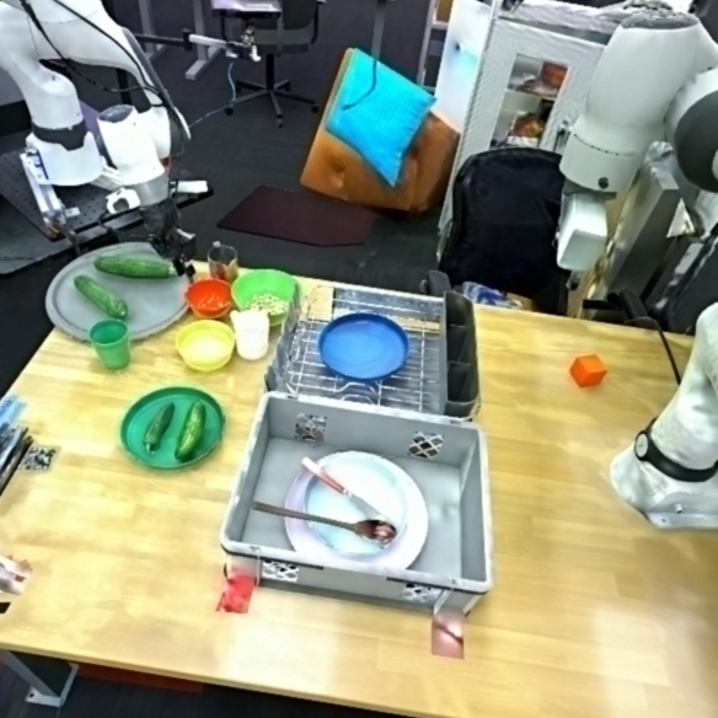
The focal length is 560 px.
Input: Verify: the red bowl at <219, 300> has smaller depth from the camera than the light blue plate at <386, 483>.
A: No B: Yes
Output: A
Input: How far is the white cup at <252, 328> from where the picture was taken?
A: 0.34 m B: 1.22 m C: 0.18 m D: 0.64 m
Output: B
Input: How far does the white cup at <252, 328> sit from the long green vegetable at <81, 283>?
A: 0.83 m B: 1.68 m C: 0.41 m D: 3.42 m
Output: C
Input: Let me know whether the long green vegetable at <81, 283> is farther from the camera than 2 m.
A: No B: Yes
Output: A
